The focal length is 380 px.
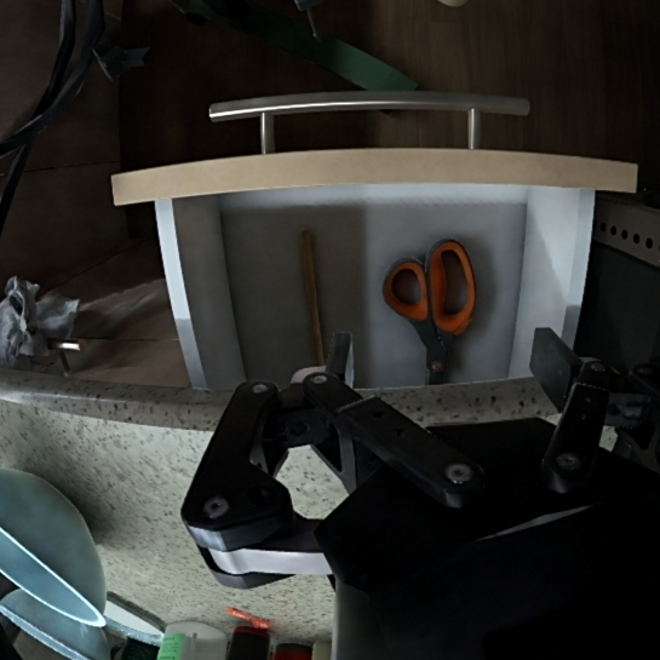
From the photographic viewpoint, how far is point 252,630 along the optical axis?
0.337 meters

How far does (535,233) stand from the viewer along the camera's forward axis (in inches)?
9.73

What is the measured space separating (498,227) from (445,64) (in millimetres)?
808

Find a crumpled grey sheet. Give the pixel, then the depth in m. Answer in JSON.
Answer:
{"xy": [4, 346], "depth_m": 0.275}

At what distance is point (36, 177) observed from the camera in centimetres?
56.3

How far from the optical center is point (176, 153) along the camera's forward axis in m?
0.932

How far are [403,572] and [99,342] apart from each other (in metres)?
0.419

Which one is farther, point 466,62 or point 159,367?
point 466,62

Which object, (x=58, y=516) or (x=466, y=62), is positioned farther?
(x=466, y=62)

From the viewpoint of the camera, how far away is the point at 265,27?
0.689 meters

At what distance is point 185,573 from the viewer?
293 millimetres

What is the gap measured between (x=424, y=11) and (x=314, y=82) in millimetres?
362

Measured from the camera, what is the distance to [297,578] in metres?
0.275

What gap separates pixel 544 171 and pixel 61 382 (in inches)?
13.28

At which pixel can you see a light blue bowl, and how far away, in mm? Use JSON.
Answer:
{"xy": [22, 510], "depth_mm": 195}

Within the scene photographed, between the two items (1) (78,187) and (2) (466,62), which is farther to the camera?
(2) (466,62)

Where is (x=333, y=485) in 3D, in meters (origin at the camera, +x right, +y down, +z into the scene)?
(0.000, 0.093, 0.216)

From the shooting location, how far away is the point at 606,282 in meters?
0.205

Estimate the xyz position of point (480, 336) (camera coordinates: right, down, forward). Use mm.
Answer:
(129, 7, 309)
